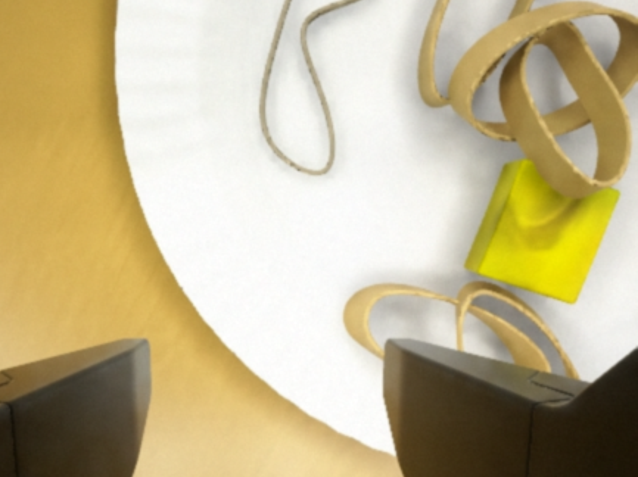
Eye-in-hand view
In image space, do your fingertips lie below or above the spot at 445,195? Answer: below
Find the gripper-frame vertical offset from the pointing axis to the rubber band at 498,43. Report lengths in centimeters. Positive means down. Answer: -6
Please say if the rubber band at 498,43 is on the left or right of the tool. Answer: right
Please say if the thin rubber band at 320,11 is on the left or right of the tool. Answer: right
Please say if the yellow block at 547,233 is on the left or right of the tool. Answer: right
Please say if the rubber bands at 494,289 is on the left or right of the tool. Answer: right
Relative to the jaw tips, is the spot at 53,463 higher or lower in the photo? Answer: lower
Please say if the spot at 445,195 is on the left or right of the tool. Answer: right
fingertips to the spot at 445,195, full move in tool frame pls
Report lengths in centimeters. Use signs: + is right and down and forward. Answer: 5, -2, 8
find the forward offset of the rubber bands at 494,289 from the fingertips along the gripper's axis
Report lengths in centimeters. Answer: 7
